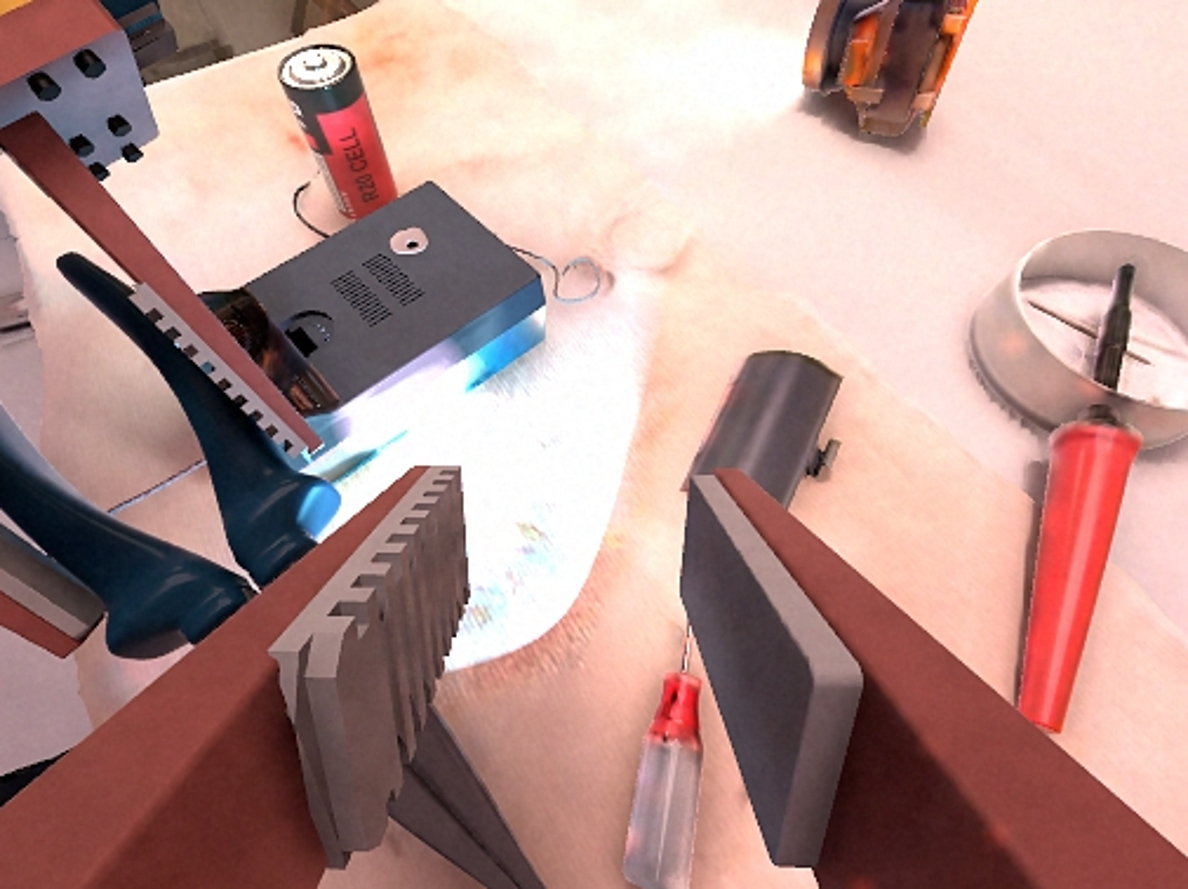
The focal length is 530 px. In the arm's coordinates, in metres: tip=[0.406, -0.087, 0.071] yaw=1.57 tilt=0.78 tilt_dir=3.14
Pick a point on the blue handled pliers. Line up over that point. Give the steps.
Blue handled pliers: at (135, 591)
Spot straight below the gripper: (574, 651)
Gap right in the image ≈ -0.086 m
Gap up in the image ≈ -0.002 m
Image right, in the arm's axes = (cos(yaw), sin(yaw)) = (cos(1.57), sin(1.57)) = (0.001, 1.000)
Image up, in the arm's axes = (-sin(yaw), cos(yaw)) = (-1.000, 0.001)
Move = gap right × image right + gap up × image up = -0.086 × (0.001, 1.000) + (-0.002) × (-1.000, 0.001) = (0.002, -0.086) m
Target = tip + move = (0.406, -0.087) + (0.002, -0.086) = (0.408, -0.173) m
Length of the move = √(0.002² + (-0.086)²) = 0.086 m
Lined up before moving (within 0.02 m)? 0.086 ≥ 0.02, so no
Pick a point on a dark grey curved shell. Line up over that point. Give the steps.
Dark grey curved shell: at (765, 391)
Spot straight below the gripper: (574, 651)
Gap right in the image ≈ 0.071 m
Gap up in the image ≈ 0.095 m
Image right, in the arm's axes = (cos(yaw), sin(yaw)) = (cos(1.57), sin(1.57)) = (0.001, 1.000)
Image up, in the arm's axes = (-sin(yaw), cos(yaw)) = (-1.000, 0.001)
Move = gap right × image right + gap up × image up = 0.071 × (0.001, 1.000) + 0.095 × (-1.000, 0.001) = (-0.095, 0.071) m
Target = tip + move = (0.406, -0.087) + (-0.095, 0.071) = (0.311, -0.016) m
Length of the move = √((-0.095)² + 0.071²) = 0.119 m
Lined up before moving (within 0.02 m)? 0.119 ≥ 0.02, so no
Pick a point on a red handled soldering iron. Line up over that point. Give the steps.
Red handled soldering iron: at (1104, 469)
Spot straight below the gripper: (574, 651)
Gap right in the image ≈ 0.172 m
Gap up in the image ≈ 0.057 m
Image right, in the arm's axes = (cos(yaw), sin(yaw)) = (cos(1.57), sin(1.57)) = (0.001, 1.000)
Image up, in the arm's axes = (-sin(yaw), cos(yaw)) = (-1.000, 0.001)
Move = gap right × image right + gap up × image up = 0.172 × (0.001, 1.000) + 0.057 × (-1.000, 0.001) = (-0.057, 0.172) m
Target = tip + move = (0.406, -0.087) + (-0.057, 0.172) = (0.349, 0.085) m
Length of the move = √((-0.057)² + 0.172²) = 0.181 m
Lined up before moving (within 0.02 m)? 0.181 ≥ 0.02, so no
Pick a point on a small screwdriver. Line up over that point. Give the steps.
Small screwdriver: at (657, 871)
Spot straight below the gripper: (574, 651)
Gap right in the image ≈ 0.022 m
Gap up in the image ≈ -0.057 m
Image right, in the arm's axes = (cos(yaw), sin(yaw)) = (cos(1.57), sin(1.57)) = (0.001, 1.000)
Image up, in the arm's axes = (-sin(yaw), cos(yaw)) = (-1.000, 0.001)
Move = gap right × image right + gap up × image up = 0.022 × (0.001, 1.000) + (-0.057) × (-1.000, 0.001) = (0.057, 0.022) m
Target = tip + move = (0.406, -0.087) + (0.057, 0.022) = (0.463, -0.065) m
Length of the move = √(0.057² + 0.022²) = 0.061 m
Lined up before moving (within 0.02 m)? 0.061 ≥ 0.02, so no
